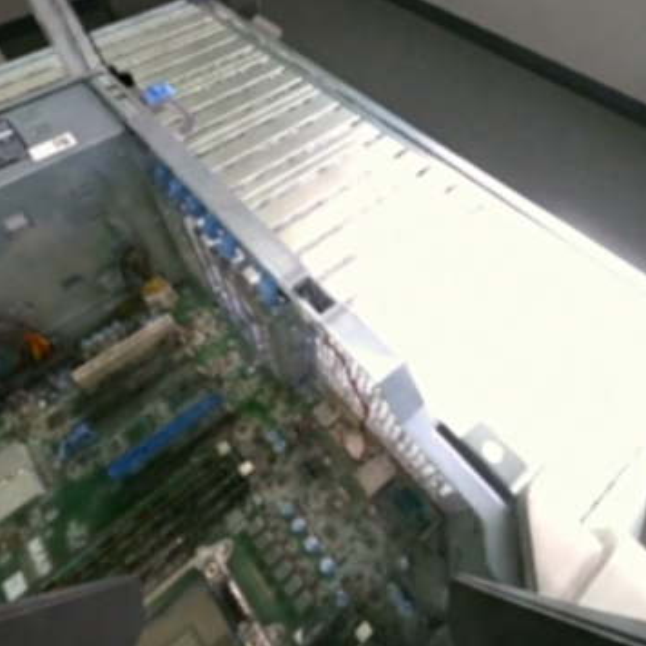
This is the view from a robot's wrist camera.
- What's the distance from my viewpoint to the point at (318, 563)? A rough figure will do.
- 26 cm
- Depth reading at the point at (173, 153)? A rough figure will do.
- 23 cm
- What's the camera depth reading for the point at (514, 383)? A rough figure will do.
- 34 cm
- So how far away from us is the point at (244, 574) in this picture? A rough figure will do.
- 25 cm
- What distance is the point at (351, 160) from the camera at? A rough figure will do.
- 48 cm
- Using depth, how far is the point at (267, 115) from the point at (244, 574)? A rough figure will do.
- 51 cm
